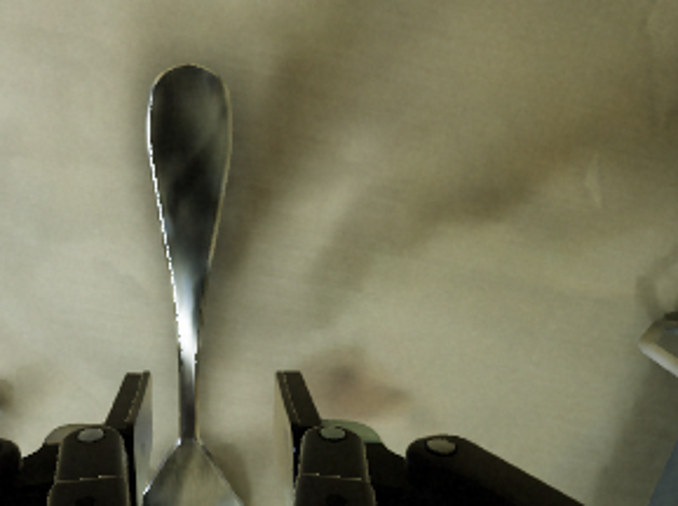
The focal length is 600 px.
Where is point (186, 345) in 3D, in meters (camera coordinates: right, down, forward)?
(-0.048, 0.028, 0.176)

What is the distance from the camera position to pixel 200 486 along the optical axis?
0.191 m

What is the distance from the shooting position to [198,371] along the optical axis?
0.600 ft

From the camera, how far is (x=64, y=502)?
8.2 centimetres

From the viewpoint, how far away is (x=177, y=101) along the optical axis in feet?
0.463

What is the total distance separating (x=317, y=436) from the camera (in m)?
0.118

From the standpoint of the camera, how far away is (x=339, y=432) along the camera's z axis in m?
0.119

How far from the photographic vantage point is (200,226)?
15.9 centimetres

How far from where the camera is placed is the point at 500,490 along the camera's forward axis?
10.5 cm

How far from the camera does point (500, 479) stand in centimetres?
10.9
